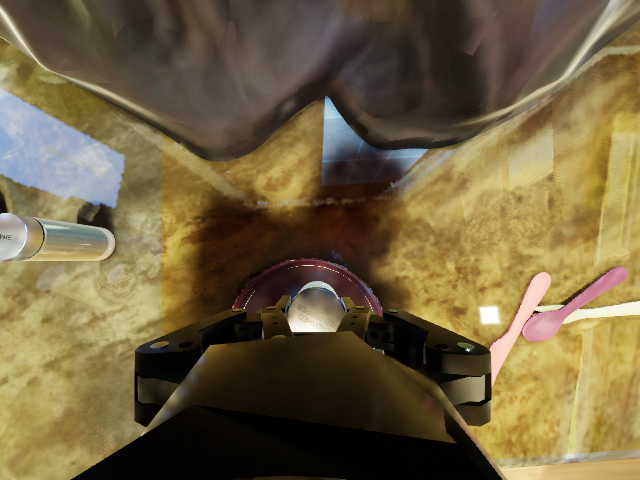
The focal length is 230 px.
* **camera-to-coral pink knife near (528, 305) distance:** 0.288 m.
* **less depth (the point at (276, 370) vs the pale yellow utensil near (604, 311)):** The point at (276, 370).
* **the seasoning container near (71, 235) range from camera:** 0.244 m.
